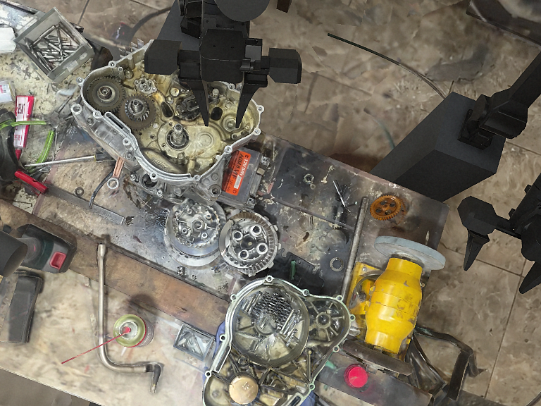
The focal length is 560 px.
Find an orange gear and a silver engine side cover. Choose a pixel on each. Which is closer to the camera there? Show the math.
Orange gear: pixel (387, 206), depth ~ 110.4 cm
Silver engine side cover: pixel (243, 363), depth ~ 96.1 cm
Compare the depths: 96.1 < 110.4
Closer to the camera: silver engine side cover
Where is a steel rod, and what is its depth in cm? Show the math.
Location: (350, 260)
Edges: (344, 286), (366, 198)
Size in the image = sqrt((366 - 344)**2 + (286 - 198)**2) = 91 px
True size ~ 18.1 cm
Depth = focal length * true size / size in the image = 560 * 18.1 / 91 = 111.4 cm
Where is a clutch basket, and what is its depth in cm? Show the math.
Location: (256, 244)
Edges: (220, 232), (276, 254)
Size in the image = sqrt((276 - 220)**2 + (254 - 232)**2) = 60 px
True size ~ 11.3 cm
Depth = focal length * true size / size in the image = 560 * 11.3 / 60 = 105.5 cm
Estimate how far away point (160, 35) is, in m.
1.165
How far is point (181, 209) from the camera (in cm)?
106.0
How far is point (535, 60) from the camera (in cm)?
95.5
